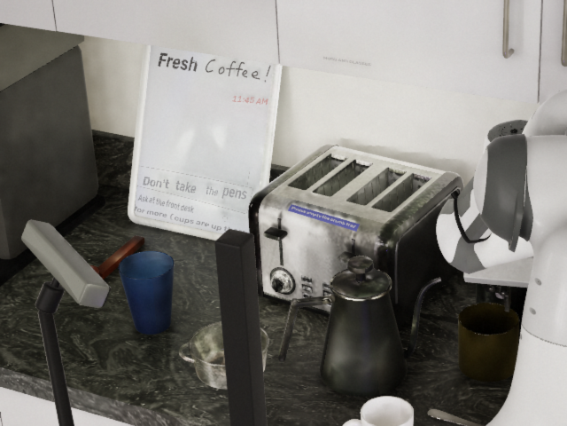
Say the depth of the black gooseneck kettle @ column 375, row 341. I need it in metres.
Roughly 2.1 meters.
Say the depth of the blue cup @ column 141, row 270. I need it in metres.
Roughly 2.3 meters.
Say the depth of the silver butter knife @ column 433, row 414. I need it in metres.
Roughly 2.0 meters.
Would the blue cup @ column 141, row 270 go between two walls 0.041 meters apart?
Nope.
What's the spatial distance between the black gooseneck kettle @ column 375, row 341 and the blue cup @ column 141, row 270 (metres)?
Roughly 0.4 meters.
